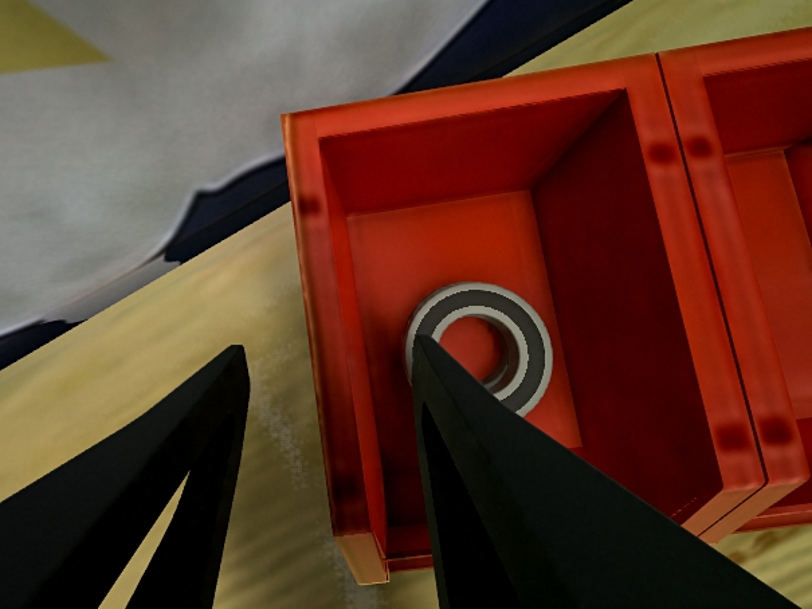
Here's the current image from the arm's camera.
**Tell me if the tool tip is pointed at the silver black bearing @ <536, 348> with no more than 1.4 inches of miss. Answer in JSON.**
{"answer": false}

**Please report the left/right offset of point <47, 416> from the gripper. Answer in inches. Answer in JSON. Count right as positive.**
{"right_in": -5.3}

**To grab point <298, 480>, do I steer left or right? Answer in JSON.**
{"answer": "left"}

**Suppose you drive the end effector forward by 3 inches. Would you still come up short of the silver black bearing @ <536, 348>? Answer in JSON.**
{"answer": false}

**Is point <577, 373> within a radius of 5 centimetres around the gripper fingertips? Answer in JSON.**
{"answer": false}

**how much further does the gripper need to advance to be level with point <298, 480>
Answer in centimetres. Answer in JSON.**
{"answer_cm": 3.4}

